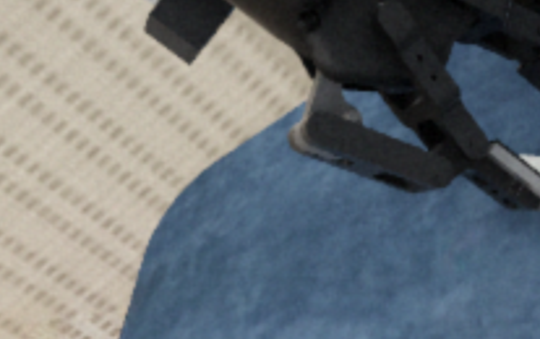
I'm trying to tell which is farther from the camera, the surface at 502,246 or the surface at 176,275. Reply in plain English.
Between the surface at 502,246 and the surface at 176,275, the more distant from the lens is the surface at 176,275.
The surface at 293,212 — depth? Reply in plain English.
Measured from the camera, the surface at 293,212 is 0.479 m away.
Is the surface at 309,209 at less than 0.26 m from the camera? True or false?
False
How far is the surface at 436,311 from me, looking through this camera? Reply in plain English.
The range from the camera to the surface at 436,311 is 0.334 m.
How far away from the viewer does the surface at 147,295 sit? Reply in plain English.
The camera sees the surface at 147,295 at a depth of 0.548 m.
